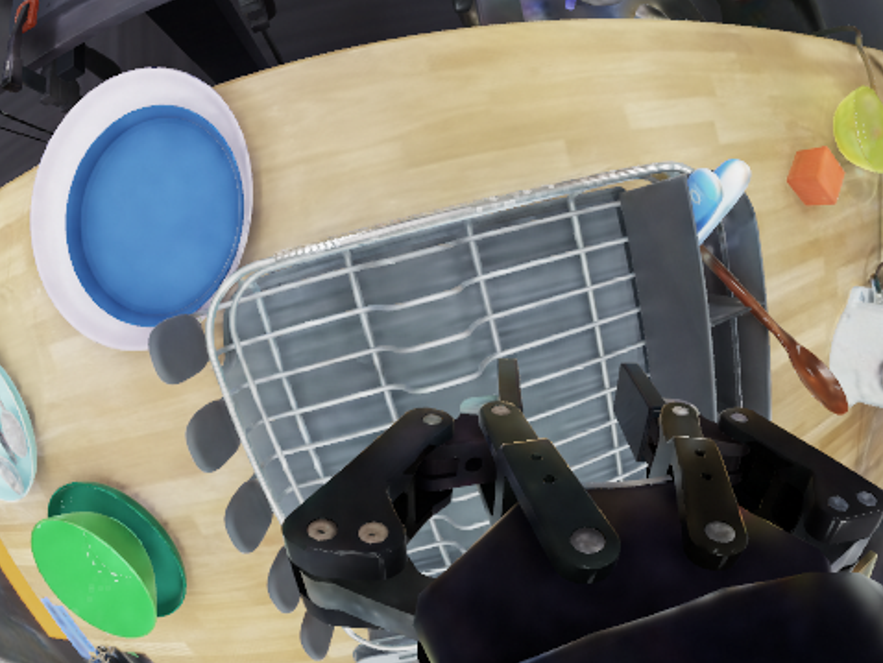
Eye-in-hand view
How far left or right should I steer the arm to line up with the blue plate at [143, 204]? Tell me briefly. For the blue plate at [143, 204]: 0.325 m to the left.
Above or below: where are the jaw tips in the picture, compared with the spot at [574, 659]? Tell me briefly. In the picture, the jaw tips are above the spot at [574, 659].
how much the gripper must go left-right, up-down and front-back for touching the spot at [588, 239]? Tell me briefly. That's 0.052 m to the right, 0.028 m up and 0.204 m forward.
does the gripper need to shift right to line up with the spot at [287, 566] Nope
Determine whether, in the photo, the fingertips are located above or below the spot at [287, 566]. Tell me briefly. The fingertips appear above the spot at [287, 566] in the photo.
